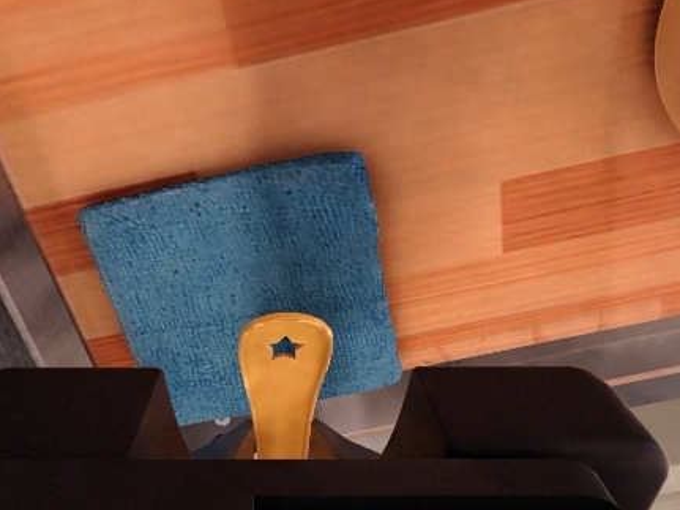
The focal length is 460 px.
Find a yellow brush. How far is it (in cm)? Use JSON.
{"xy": [267, 389], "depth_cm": 14.4}
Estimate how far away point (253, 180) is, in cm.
15.7
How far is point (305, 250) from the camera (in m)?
0.167
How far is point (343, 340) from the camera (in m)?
0.183
